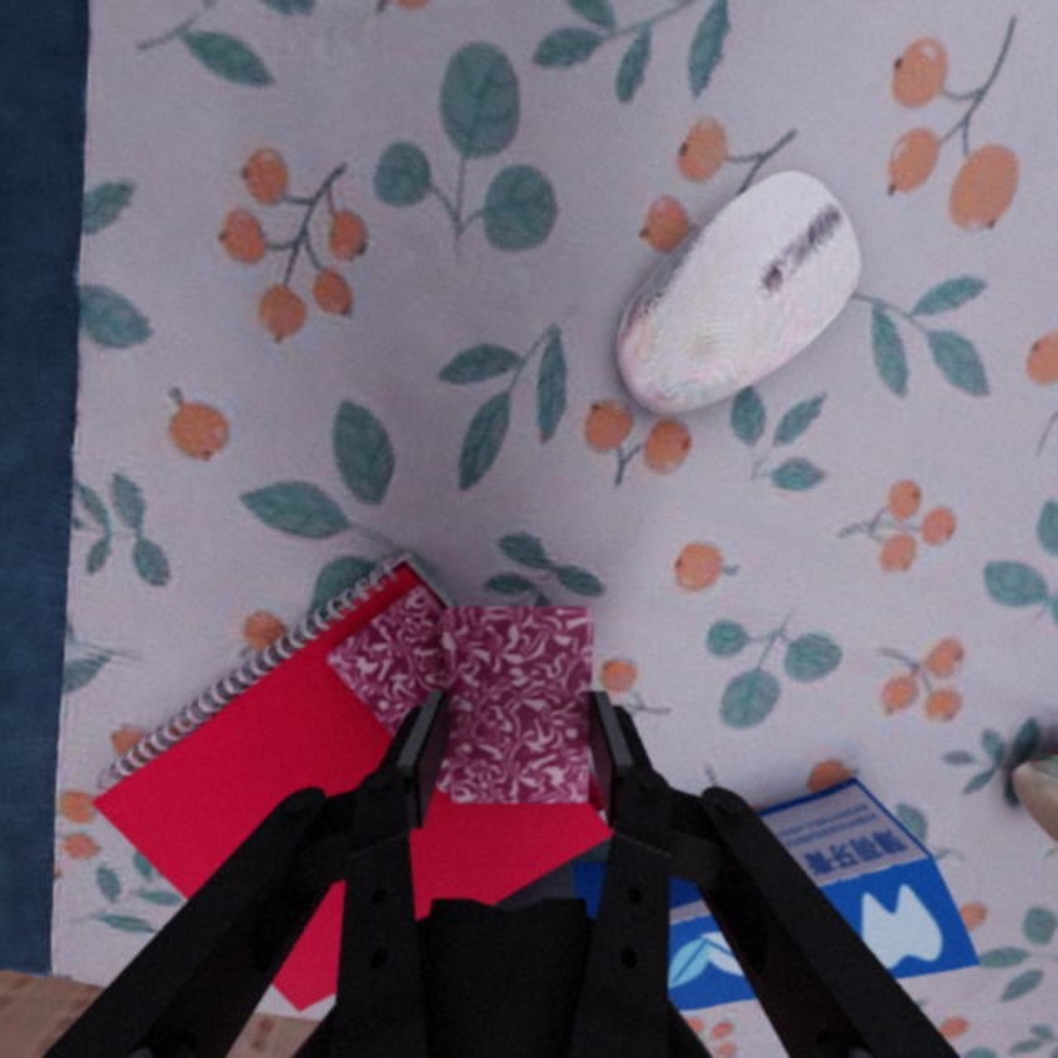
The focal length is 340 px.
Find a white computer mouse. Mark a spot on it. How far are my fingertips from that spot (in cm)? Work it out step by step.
Where the fingertips would meet: pixel (518, 717), depth ~ 13.5 cm
White computer mouse: pixel (784, 257), depth ~ 11.8 cm
Ahead = object depth - fingertip depth = 11.8 - 13.5 = -1.7 cm
Right of the fingertips ~ 9.2 cm
Down from the fingertips ~ -16.8 cm
Distance = sqrt(ahead**2 + right**2 + down**2) = sqrt((-1.7)**2 + 9.2**2 + (-16.8)**2) = 19.2 cm
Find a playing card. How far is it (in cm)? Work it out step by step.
Position in the image: (495, 718)
Opposite edges: (448, 705), (588, 705)
Size in the image = 588 - 448 = 140 px
Actual size ~ 5.5 cm
Distance from the camera = focal length * actual size / size in the image = 340 * 5.5 / 140 = 13.4 cm
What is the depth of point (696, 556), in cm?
16.9
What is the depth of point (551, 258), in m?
0.14
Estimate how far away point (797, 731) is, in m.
0.19
